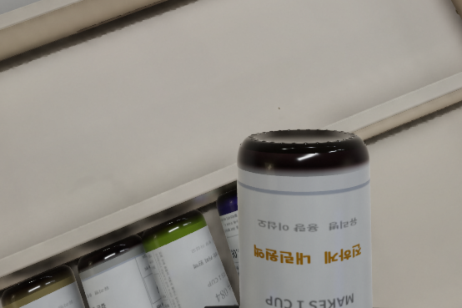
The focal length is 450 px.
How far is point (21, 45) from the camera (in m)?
0.188
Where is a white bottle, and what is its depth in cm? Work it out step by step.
Location: (288, 234)
Edges: (239, 270), (371, 268)
Apparent span = sqrt((371 - 239)^2 + (270 - 268)^2) = 132 px
Real span: about 2.2 cm
Distance from the camera = focal length * real span / apparent span = 450 * 2.2 / 132 = 7.5 cm
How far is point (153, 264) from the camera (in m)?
0.157
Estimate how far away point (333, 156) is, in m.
0.071
